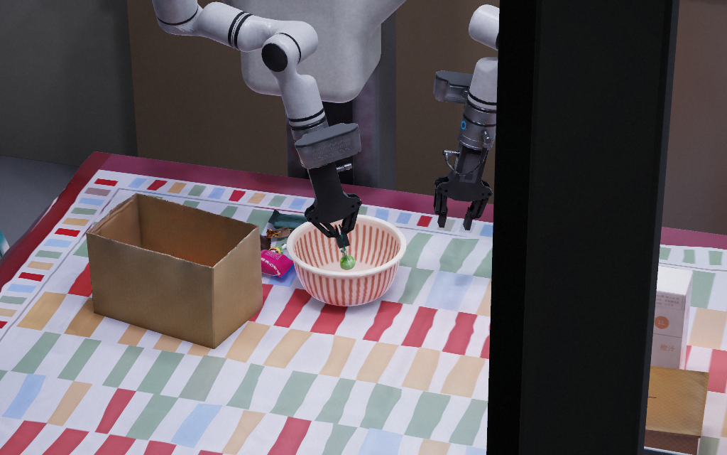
Looking through the camera, the point at (182, 146) is about 4.44 m away.
Measured from the camera, the brown cardboard box at (187, 305) is 3.01 m away.
Between the point at (423, 39) and the point at (322, 286), the one that comes first in depth is the point at (322, 286).
Looking at the point at (397, 33) and the point at (377, 112), the camera sits closer to the point at (377, 112).
The distance from the camera to the point at (335, 197) is 3.05 m.
In camera coordinates, the point at (221, 315) has a depth of 3.02 m.
Measured in 3D, the distance from the point at (397, 33) to the brown cardboard box at (187, 305) is 1.29 m.
